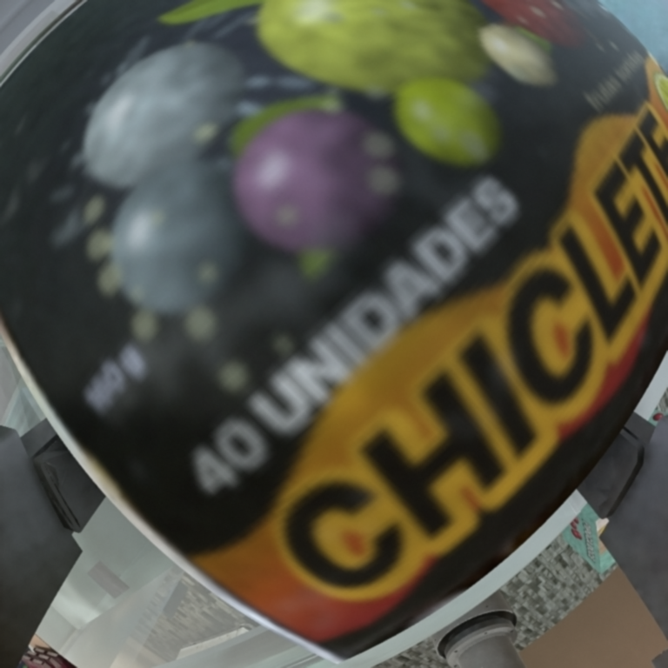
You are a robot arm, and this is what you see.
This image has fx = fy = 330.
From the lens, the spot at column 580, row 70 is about 0.029 metres away.
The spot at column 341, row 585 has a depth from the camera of 0.030 metres.
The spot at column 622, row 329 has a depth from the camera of 0.030 metres.
